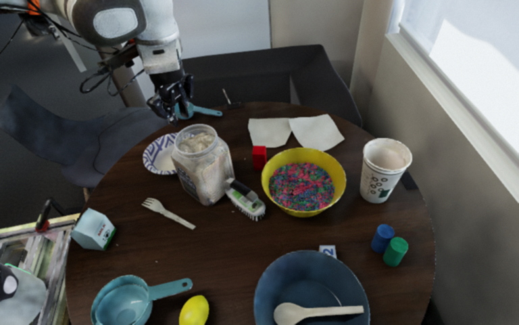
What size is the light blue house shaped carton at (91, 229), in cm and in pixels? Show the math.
Actual size ≈ 8.0 cm
Opposite edges: (77, 221), (110, 241)
Apparent size = √((110 − 77)² + (241 − 221)²) = 39 px
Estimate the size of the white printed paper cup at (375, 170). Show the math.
Actual size ≈ 13.7 cm
Opposite edges: (360, 194), (396, 140)
Apparent size = √((396 − 360)² + (194 − 140)²) = 65 px
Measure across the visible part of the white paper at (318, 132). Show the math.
Actual size ≈ 12.1 cm
Opposite edges: (294, 136), (339, 130)
Apparent size = √((339 − 294)² + (136 − 130)²) = 45 px
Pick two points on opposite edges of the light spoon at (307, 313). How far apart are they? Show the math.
Actual size ≈ 12.7 cm
Opposite edges: (273, 313), (351, 313)
Apparent size = 351 − 273 = 78 px
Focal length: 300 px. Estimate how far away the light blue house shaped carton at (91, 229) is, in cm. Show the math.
Depth = focal length × actual size ÷ apparent size = 300 × 8.0 ÷ 39 = 61.5 cm
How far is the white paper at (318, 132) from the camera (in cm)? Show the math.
Depth = focal length × actual size ÷ apparent size = 300 × 12.1 ÷ 45 = 80.7 cm
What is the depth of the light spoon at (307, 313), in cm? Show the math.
Depth = focal length × actual size ÷ apparent size = 300 × 12.7 ÷ 78 = 48.8 cm
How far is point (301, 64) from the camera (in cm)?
170.1
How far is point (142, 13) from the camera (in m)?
0.51
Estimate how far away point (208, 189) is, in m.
0.63
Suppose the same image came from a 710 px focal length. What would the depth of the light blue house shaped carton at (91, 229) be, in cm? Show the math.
Depth = focal length × actual size ÷ apparent size = 710 × 8.0 ÷ 39 = 145.6 cm
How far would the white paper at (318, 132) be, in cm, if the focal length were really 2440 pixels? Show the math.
Depth = focal length × actual size ÷ apparent size = 2440 × 12.1 ÷ 45 = 656.1 cm
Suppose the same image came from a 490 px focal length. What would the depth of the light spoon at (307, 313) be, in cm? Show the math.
Depth = focal length × actual size ÷ apparent size = 490 × 12.7 ÷ 78 = 79.8 cm
